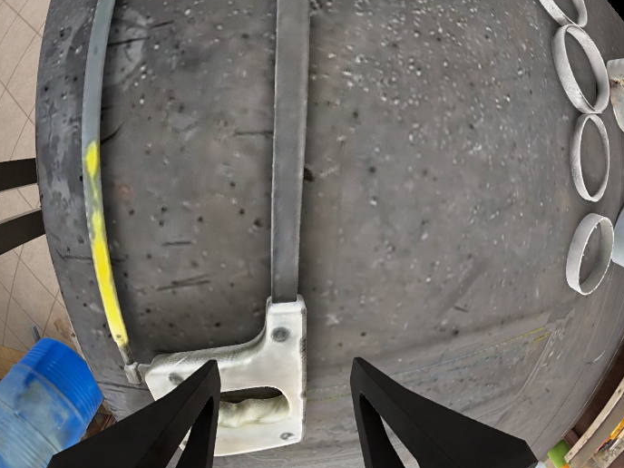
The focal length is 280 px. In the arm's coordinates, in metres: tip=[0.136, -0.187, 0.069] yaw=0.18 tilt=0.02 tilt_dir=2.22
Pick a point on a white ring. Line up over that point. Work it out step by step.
White ring: at (577, 140)
Spot straight below the gripper: (284, 320)
Gap right in the picture ~ 0.220 m
Gap up in the picture ~ 0.127 m
Picture right, in the arm's axes = (cos(yaw), sin(yaw)) = (cos(0.18), sin(0.18)) = (0.984, 0.179)
Picture up, in the arm's axes = (-sin(yaw), cos(yaw)) = (-0.179, 0.984)
Move = gap right * picture right + gap up * picture up = 0.220 * (0.984, 0.179) + 0.127 * (-0.179, 0.984) = (0.194, 0.164) m
Goal = tip + move = (0.136, -0.187) + (0.194, 0.164) = (0.330, -0.023) m
Distance to move = sqrt(0.194**2 + 0.164**2) = 0.254 m
Already lined up (within 0.02 m)? 0.254 >= 0.02, so no
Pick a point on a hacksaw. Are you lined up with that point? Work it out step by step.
Hacksaw: at (259, 416)
Spot straight below the gripper: (284, 320)
Gap right in the picture ~ -0.017 m
Gap up in the picture ~ -0.080 m
Picture right, in the arm's axes = (cos(yaw), sin(yaw)) = (cos(0.18), sin(0.18)) = (0.984, 0.179)
Picture up, in the arm's axes = (-sin(yaw), cos(yaw)) = (-0.179, 0.984)
Move = gap right * picture right + gap up * picture up = -0.017 * (0.984, 0.179) + (-0.080) * (-0.179, 0.984) = (-0.002, -0.082) m
Goal = tip + move = (0.136, -0.187) + (-0.002, -0.082) = (0.134, -0.269) m
Distance to move = sqrt((-0.002)**2 + (-0.082)**2) = 0.082 m
Lined up (within 0.02 m)? 0.082 >= 0.02, so no
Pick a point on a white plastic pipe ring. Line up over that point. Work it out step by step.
White plastic pipe ring: at (574, 265)
Spot straight below the gripper: (284, 320)
Gap right in the picture ~ 0.245 m
Gap up in the picture ~ 0.026 m
Picture right, in the arm's axes = (cos(yaw), sin(yaw)) = (cos(0.18), sin(0.18)) = (0.984, 0.179)
Picture up, in the arm's axes = (-sin(yaw), cos(yaw)) = (-0.179, 0.984)
Move = gap right * picture right + gap up * picture up = 0.245 * (0.984, 0.179) + 0.026 * (-0.179, 0.984) = (0.236, 0.069) m
Goal = tip + move = (0.136, -0.187) + (0.236, 0.069) = (0.372, -0.118) m
Distance to move = sqrt(0.236**2 + 0.069**2) = 0.246 m
Already lined up (within 0.02 m)? 0.246 >= 0.02, so no
